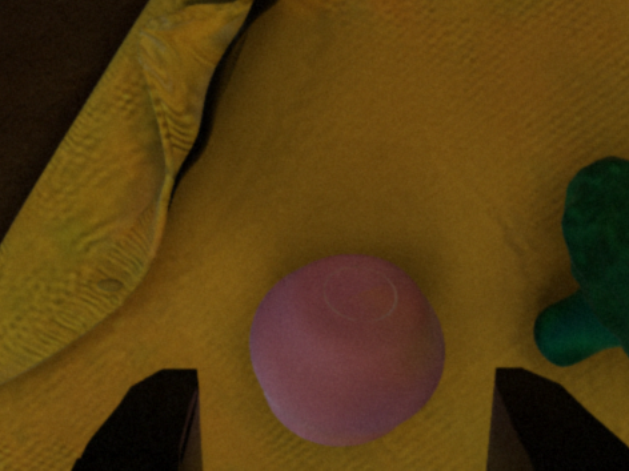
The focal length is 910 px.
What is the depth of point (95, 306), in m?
0.22
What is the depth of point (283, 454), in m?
0.23
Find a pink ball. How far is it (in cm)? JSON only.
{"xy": [307, 339], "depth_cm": 18.5}
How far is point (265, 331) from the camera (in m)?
0.19
